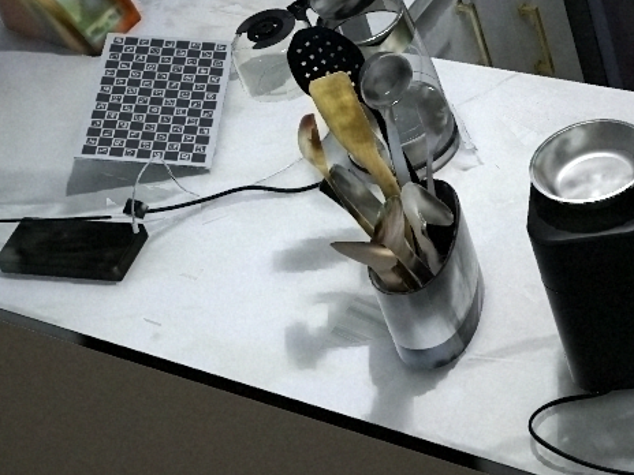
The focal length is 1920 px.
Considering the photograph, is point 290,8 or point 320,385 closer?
point 320,385

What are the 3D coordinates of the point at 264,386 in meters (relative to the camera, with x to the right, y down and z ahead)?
(-0.066, 0.188, 2.420)

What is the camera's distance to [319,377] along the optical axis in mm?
2404

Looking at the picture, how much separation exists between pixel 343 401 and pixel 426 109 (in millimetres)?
374

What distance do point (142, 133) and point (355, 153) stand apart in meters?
0.546

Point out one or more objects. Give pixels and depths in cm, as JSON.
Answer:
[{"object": "black power strip", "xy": [28, 247], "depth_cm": 272.2}, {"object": "chequered board", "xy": [167, 107], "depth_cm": 286.0}, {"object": "steel utensil holder", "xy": [452, 303], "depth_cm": 231.6}, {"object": "wooden spoon", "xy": [312, 146], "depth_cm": 227.0}, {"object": "wooden turner", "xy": [357, 134], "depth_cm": 235.4}]

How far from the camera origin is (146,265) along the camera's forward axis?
8.736ft

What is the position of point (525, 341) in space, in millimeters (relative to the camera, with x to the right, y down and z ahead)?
(253, 127, 2345)

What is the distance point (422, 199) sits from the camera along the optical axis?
2.324m

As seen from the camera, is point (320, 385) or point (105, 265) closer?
point (320, 385)

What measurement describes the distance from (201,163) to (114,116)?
0.551 ft

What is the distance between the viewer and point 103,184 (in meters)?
2.828

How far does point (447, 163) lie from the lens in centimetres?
263.2

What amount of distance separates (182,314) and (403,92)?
0.449 m

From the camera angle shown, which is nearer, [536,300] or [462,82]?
[536,300]

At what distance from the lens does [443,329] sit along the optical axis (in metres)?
2.318

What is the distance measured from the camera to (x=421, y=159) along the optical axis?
8.561 ft

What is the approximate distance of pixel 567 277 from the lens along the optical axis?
212.4cm
